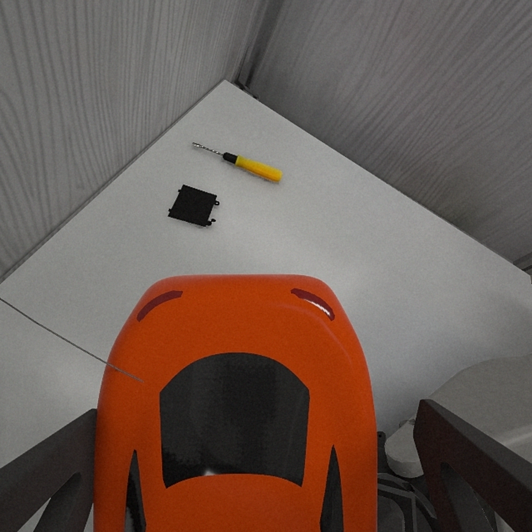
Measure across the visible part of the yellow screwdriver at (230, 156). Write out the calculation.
Real size ≈ 13.7 cm
Edges: (193, 142), (281, 177)
Apparent size = √((281 - 193)² + (177 - 142)²) = 95 px
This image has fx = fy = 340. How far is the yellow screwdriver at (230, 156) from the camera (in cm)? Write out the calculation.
Distance = focal length · real size / apparent size = 340 · 13.7 / 95 = 49.0 cm
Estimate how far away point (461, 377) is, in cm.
30.5
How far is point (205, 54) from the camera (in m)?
0.482
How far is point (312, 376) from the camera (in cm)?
8.9
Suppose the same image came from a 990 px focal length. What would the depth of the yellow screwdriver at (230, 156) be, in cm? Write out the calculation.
Distance = focal length · real size / apparent size = 990 · 13.7 / 95 = 142.8 cm
